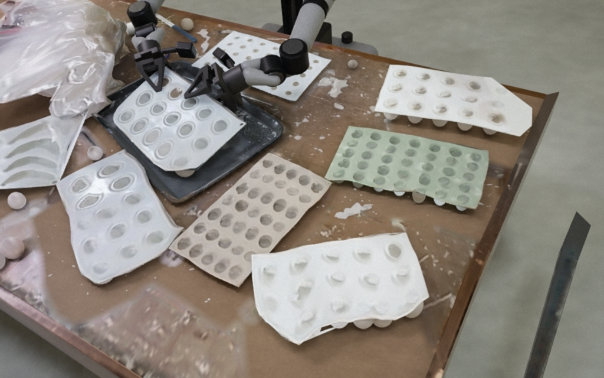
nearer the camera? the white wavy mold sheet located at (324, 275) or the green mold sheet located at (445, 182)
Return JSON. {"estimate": "white wavy mold sheet"}
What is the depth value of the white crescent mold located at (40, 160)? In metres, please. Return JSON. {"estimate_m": 1.30}
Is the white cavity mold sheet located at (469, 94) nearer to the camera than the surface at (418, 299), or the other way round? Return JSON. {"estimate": "surface at (418, 299)"}
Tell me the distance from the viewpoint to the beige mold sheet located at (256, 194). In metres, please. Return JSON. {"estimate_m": 1.19}
